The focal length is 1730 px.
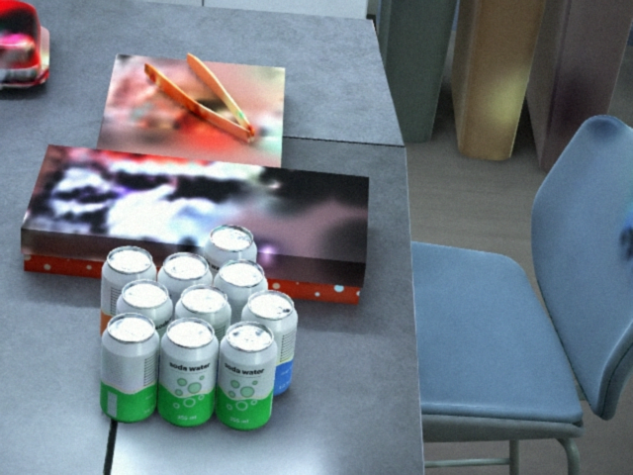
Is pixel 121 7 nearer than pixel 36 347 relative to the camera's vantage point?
No

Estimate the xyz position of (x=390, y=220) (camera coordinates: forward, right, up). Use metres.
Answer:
(2.417, 0.103, 0.024)

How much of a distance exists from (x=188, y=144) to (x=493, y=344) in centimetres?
66.7

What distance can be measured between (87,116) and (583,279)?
2.782 ft

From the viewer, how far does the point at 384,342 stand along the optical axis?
218.4 cm

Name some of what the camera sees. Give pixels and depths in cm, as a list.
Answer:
- red box (297,288): 223.5 cm

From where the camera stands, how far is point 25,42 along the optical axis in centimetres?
259.3

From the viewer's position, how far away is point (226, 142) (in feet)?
8.072

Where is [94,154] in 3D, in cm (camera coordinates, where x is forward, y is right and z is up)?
(235.7, -30.3, 11.3)

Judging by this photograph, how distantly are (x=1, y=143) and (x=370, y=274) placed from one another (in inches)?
23.09

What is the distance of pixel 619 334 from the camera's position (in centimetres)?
263.9

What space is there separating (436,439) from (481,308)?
13.72 inches

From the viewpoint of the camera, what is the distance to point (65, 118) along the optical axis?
256.3cm

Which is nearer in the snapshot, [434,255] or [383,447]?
[383,447]

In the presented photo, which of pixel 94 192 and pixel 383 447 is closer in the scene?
pixel 383 447

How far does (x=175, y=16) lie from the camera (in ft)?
9.396

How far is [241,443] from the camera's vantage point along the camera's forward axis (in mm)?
2001

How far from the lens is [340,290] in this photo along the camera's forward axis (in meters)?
2.234
